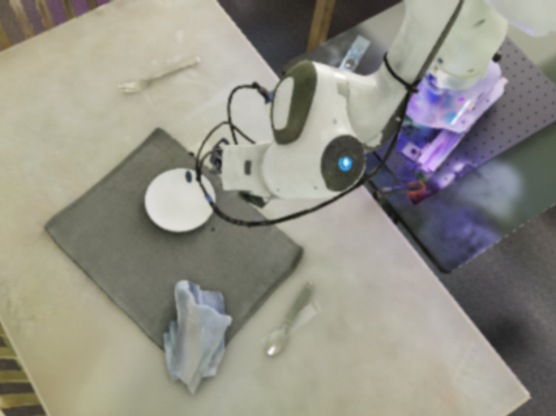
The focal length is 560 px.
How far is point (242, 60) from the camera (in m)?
1.270
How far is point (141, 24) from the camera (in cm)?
130.3
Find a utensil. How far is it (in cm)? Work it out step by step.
Pixel: (278, 339)
Edges: (268, 353), (313, 286)
Apparent span = √((313 − 268)² + (353 − 286)²) = 81 px
Actual span ≈ 15.7 cm
Distance from the camera = focal length × actual span / apparent span = 560 × 15.7 / 81 = 108.5 cm
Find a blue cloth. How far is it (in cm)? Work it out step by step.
Pixel: (205, 347)
Edges: (184, 383), (206, 290)
Apparent span = √((206 − 184)² + (383 − 290)²) = 96 px
Actual span ≈ 18.1 cm
Distance from the camera = focal length × actual span / apparent span = 560 × 18.1 / 96 = 105.6 cm
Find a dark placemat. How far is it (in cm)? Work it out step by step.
Pixel: (116, 209)
Edges: (100, 180), (251, 316)
Apparent span = √((251 − 100)² + (316 − 180)²) = 203 px
Actual span ≈ 42.2 cm
Distance from the camera = focal length × actual span / apparent span = 560 × 42.2 / 203 = 116.4 cm
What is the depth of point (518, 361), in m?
1.799
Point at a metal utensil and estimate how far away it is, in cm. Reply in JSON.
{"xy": [139, 84], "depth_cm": 124.2}
